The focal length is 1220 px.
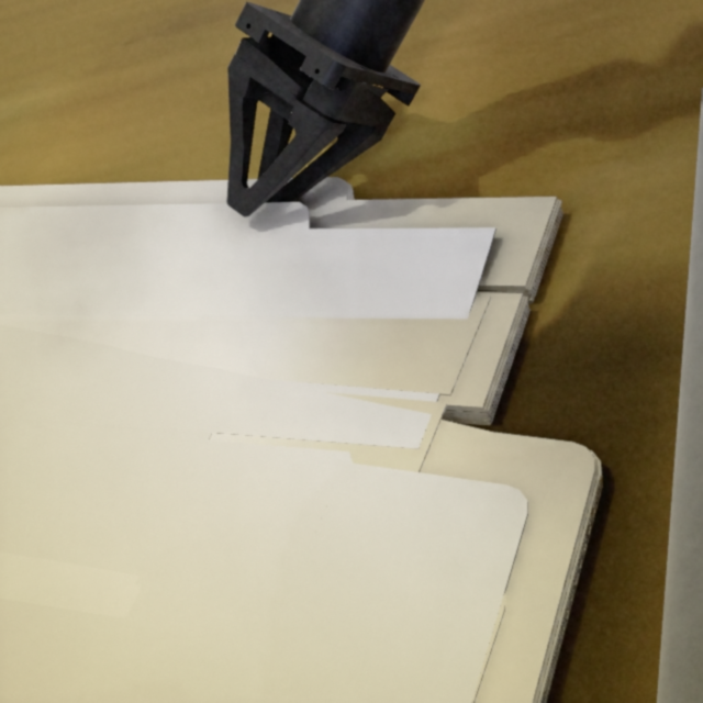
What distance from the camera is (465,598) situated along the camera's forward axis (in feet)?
1.534

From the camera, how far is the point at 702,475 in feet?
0.875

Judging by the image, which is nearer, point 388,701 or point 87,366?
point 388,701

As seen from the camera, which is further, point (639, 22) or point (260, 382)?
point (639, 22)

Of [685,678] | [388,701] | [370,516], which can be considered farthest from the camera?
[370,516]

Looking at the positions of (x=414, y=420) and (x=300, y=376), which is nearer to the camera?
(x=414, y=420)

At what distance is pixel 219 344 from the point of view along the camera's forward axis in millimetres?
618

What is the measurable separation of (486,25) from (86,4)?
1.222 ft

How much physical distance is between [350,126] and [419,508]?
0.243m

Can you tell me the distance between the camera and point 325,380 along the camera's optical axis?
57.5 cm

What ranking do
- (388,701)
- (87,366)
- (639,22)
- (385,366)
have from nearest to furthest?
1. (388,701)
2. (385,366)
3. (87,366)
4. (639,22)

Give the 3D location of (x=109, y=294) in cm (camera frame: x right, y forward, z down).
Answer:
(-13.3, 67.3, -3.1)

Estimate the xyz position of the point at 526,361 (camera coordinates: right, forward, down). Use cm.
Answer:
(8.1, 56.2, 0.5)

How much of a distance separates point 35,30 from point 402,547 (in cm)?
65.4

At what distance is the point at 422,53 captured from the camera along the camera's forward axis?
0.777 meters

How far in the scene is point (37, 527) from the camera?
0.566 meters

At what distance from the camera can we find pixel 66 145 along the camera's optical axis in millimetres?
836

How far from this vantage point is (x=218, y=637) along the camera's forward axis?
0.491 metres

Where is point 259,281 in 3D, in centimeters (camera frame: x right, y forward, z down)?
(-4.8, 63.9, -3.6)

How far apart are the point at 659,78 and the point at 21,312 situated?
0.381m

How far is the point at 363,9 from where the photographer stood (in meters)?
0.606

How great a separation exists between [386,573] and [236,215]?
0.864 ft

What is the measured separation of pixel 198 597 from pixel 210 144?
35.9 cm
